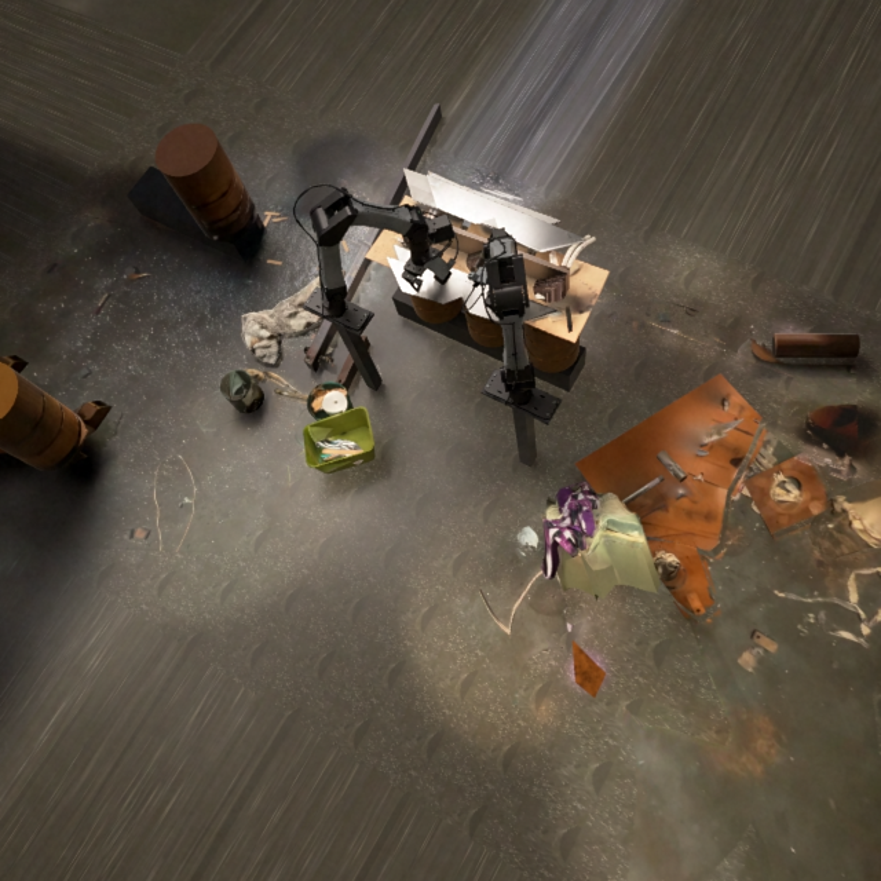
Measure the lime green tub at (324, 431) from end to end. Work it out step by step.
Actual size ≈ 24.7 cm
Opposite edges: (305, 453), (371, 431)
Size in pixels = √((371 − 305)² + (453 − 431)²) = 70 px
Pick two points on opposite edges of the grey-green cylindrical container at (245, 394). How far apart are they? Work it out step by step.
Actual size ≈ 16.0 cm
Opposite edges: (225, 374), (258, 407)
Size in pixels = √((258 − 225)² + (407 − 374)²) = 47 px
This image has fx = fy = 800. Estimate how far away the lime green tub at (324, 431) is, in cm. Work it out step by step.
Distance from the camera = focal length × actual size / size in pixels = 800 × 24.7 / 70 = 282.3 cm
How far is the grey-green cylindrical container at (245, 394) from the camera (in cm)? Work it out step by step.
Distance from the camera = focal length × actual size / size in pixels = 800 × 16.0 / 47 = 272.3 cm
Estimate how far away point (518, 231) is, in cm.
236.4
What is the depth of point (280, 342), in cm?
296.6
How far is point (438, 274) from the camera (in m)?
2.271
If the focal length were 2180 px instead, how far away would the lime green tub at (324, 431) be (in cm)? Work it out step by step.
Distance from the camera = focal length × actual size / size in pixels = 2180 × 24.7 / 70 = 769.2 cm
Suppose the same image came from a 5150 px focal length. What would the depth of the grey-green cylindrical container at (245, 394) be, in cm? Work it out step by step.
Distance from the camera = focal length × actual size / size in pixels = 5150 × 16.0 / 47 = 1753.2 cm
